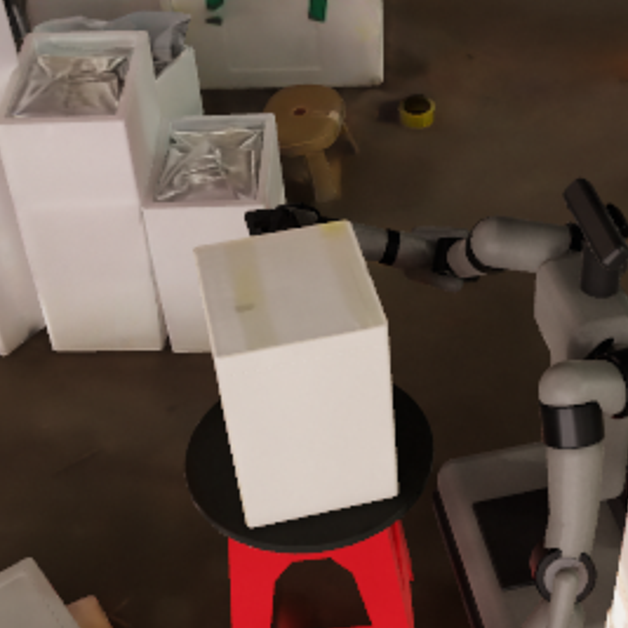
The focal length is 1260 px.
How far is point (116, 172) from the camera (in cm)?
256.0
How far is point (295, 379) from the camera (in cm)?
168.2
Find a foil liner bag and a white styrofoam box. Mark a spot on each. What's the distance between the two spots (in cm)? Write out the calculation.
Foil liner bag: at (64, 74), depth ≈ 262.4 cm
White styrofoam box: at (111, 161), depth ≈ 254.0 cm
Difference in the image plane ≈ 22.6 cm
Depth difference = 262.4 − 254.0 = 8.4 cm
Total distance = √(difference in the image plane² + depth difference²) = √(22.6² + 8.4²) = 24.1 cm
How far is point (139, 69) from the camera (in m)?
2.632
